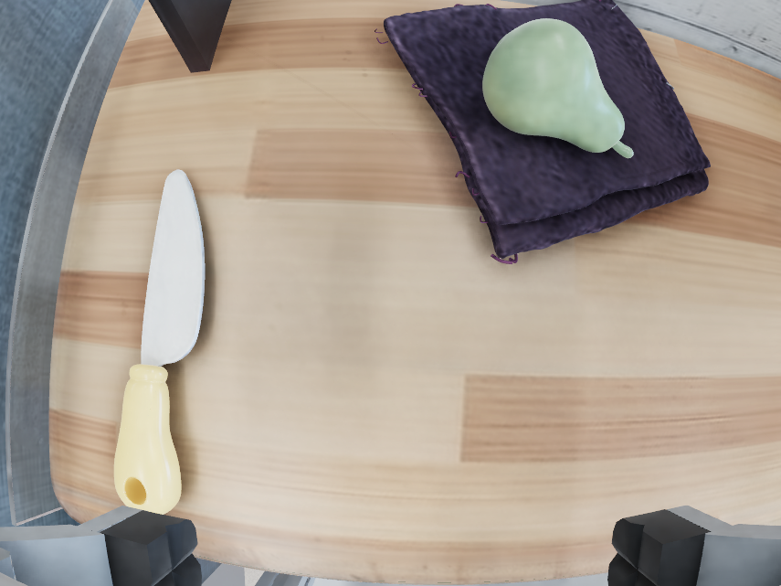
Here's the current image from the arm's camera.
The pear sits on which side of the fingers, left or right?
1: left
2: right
2
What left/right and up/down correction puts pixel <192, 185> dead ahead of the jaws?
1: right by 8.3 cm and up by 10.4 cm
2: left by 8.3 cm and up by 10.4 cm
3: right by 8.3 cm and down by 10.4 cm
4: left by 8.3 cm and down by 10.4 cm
2
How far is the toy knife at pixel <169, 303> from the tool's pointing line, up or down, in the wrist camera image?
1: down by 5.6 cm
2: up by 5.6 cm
2
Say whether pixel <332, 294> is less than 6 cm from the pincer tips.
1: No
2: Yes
1
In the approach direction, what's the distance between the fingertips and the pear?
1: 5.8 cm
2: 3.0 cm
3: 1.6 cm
2
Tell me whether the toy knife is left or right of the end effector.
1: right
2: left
2
